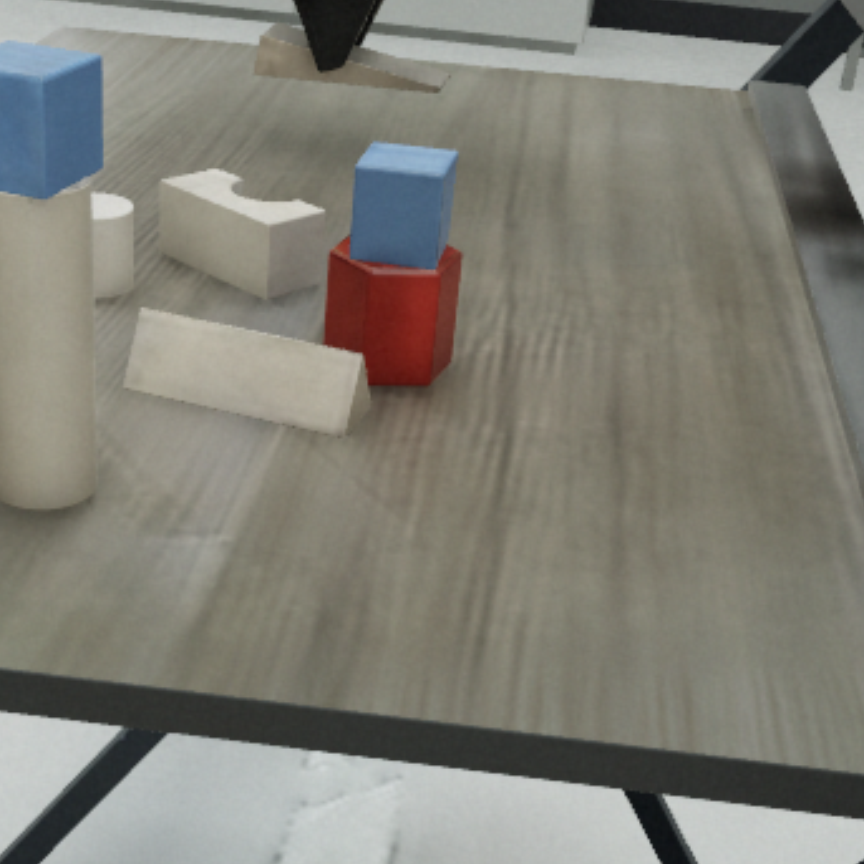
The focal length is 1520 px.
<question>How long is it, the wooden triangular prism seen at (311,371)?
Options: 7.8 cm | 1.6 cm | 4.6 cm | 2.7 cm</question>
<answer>7.8 cm</answer>
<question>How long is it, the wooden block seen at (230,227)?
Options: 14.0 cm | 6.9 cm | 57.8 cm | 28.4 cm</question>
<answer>6.9 cm</answer>
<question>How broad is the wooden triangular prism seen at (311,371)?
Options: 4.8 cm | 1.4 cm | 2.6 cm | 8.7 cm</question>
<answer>2.6 cm</answer>
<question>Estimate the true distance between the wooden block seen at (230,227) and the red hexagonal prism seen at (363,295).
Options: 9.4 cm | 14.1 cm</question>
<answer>9.4 cm</answer>
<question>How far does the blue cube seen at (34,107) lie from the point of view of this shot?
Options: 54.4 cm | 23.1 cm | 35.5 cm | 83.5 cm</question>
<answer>35.5 cm</answer>
